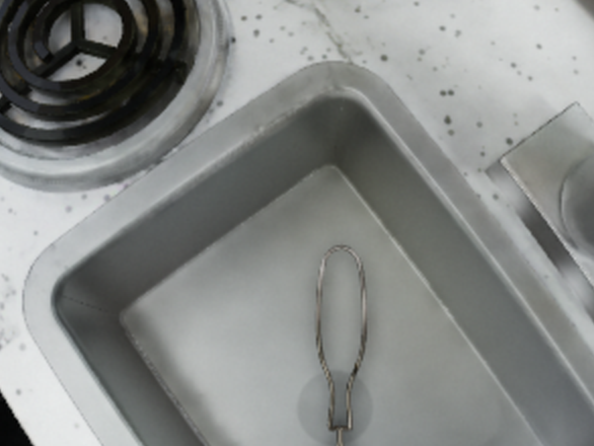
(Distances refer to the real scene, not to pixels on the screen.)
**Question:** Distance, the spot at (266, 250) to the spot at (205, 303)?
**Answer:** about 41 mm

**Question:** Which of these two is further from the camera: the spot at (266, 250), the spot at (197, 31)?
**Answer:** the spot at (266, 250)

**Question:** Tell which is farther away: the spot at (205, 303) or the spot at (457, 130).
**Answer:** the spot at (205, 303)

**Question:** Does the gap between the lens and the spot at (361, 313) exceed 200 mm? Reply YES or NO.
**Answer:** YES

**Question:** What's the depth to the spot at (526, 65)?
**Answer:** about 272 mm

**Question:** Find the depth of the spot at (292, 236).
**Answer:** about 318 mm

